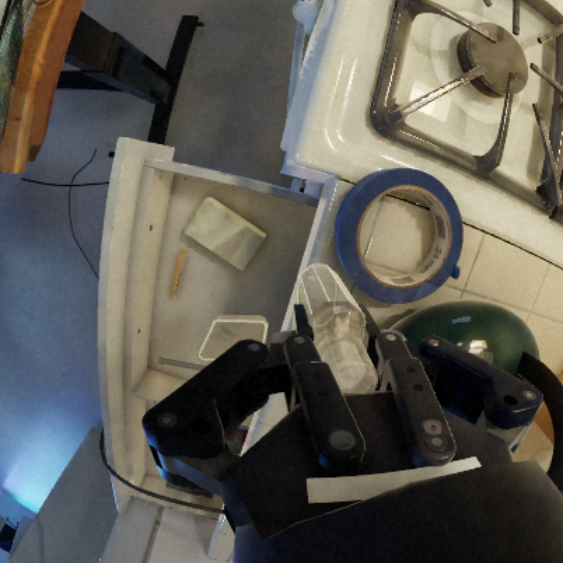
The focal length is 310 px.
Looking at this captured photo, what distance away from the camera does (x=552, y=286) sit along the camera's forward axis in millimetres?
268

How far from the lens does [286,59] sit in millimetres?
977

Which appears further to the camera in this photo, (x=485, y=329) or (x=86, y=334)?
(x=86, y=334)

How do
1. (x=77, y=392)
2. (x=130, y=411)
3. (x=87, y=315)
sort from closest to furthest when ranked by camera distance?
(x=130, y=411), (x=87, y=315), (x=77, y=392)

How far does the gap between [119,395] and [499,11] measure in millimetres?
752

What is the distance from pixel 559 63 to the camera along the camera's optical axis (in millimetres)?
190

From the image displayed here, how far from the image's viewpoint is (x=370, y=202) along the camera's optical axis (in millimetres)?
220

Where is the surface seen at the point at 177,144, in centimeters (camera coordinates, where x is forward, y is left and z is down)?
(108.9, 40.5, -52.9)

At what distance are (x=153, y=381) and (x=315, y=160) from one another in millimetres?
446

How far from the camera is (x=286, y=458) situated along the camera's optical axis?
7.0 cm

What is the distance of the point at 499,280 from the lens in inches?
10.48

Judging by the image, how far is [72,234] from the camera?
120.6cm

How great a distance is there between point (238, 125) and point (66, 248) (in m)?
0.974

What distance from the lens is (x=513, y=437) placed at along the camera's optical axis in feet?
0.243

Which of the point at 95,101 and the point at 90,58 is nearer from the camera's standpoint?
the point at 90,58

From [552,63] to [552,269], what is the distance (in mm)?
261

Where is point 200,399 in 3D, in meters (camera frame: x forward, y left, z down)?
(0.088, 0.024, 0.036)
